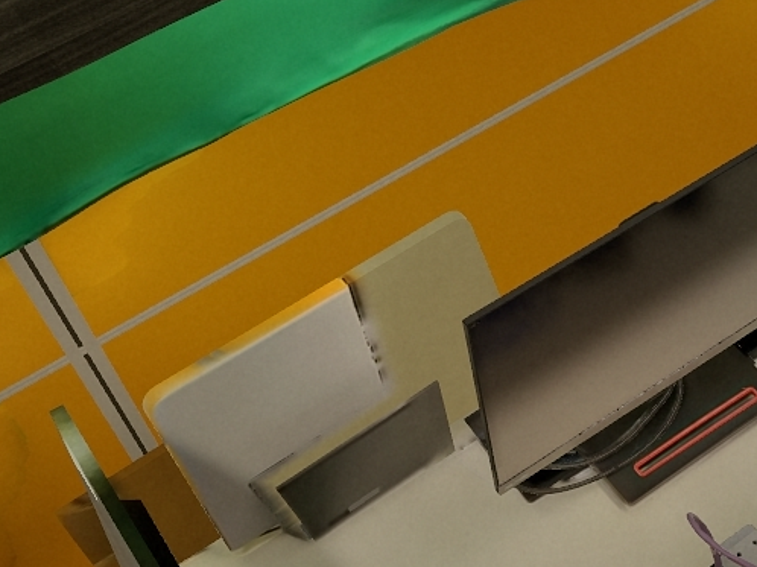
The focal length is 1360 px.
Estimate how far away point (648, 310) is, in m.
1.313
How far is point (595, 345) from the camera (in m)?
1.296
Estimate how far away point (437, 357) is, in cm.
147.1
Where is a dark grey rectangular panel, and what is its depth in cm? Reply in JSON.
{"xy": [394, 465], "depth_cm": 148.6}
